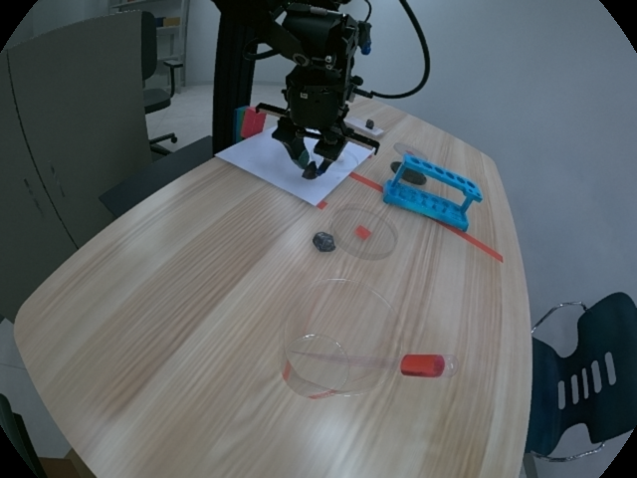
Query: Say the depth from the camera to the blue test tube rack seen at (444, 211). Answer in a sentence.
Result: The blue test tube rack seen at (444, 211) sits about 0.398 m away.
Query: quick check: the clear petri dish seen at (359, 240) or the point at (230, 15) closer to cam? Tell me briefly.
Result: The point at (230, 15), it seems.
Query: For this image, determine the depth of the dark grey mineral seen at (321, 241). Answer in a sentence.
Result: I'd estimate 0.299 m.
